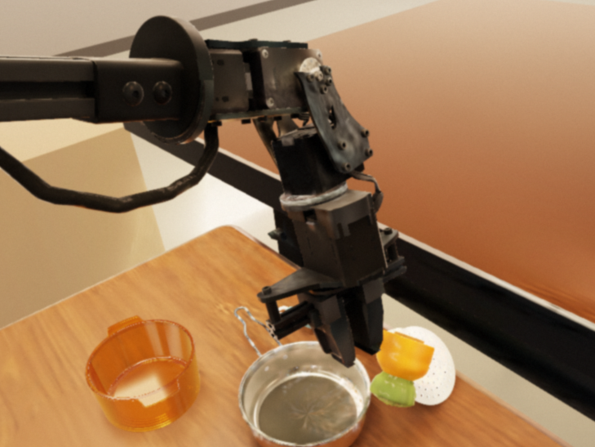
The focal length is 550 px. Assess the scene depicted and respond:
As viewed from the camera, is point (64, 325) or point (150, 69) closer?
point (150, 69)

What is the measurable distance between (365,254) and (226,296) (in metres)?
0.276

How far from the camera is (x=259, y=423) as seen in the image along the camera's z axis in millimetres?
412

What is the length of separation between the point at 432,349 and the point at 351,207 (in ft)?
0.459

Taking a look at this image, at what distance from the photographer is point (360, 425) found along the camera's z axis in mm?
388

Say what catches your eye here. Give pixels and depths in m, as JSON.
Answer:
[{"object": "silver pot", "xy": [281, 390], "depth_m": 0.437}, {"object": "amber bowl", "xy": [153, 356], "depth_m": 0.478}]

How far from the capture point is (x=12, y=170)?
193 millimetres

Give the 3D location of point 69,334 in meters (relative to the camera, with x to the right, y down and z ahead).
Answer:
(-0.213, 0.104, 0.517)

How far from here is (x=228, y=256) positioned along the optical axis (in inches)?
23.67

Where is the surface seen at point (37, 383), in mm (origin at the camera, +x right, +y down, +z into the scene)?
(-221, 136, 468)

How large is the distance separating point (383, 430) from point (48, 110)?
0.317 metres

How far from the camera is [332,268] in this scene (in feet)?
0.988

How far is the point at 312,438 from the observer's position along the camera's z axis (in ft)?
1.302

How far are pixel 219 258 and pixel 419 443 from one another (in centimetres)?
29.4

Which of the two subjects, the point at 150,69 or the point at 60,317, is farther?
the point at 60,317

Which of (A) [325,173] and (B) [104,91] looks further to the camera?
(A) [325,173]

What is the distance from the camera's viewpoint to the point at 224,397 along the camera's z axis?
1.435ft

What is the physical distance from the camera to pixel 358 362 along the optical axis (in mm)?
416
